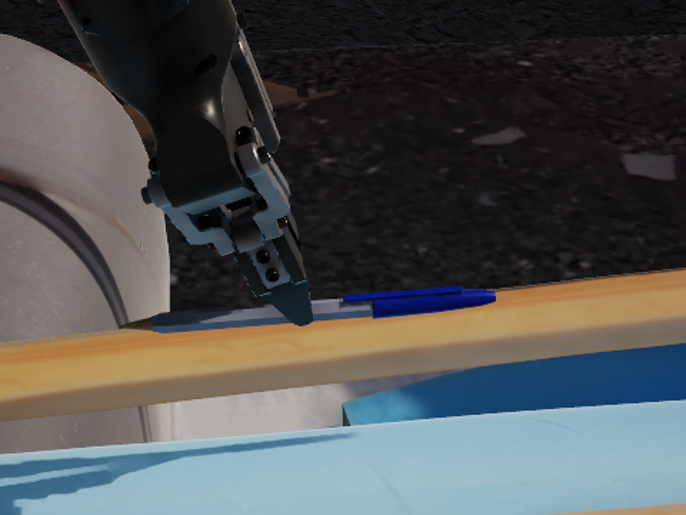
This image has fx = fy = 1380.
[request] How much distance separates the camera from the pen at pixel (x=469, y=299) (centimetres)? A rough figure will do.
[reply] around 55 cm
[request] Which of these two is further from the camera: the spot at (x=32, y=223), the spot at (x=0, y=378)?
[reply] the spot at (x=32, y=223)
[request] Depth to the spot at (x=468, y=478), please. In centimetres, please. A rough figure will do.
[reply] around 53 cm
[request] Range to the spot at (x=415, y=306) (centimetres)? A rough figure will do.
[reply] around 55 cm
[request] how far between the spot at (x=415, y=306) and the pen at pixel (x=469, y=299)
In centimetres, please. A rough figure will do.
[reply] around 2 cm
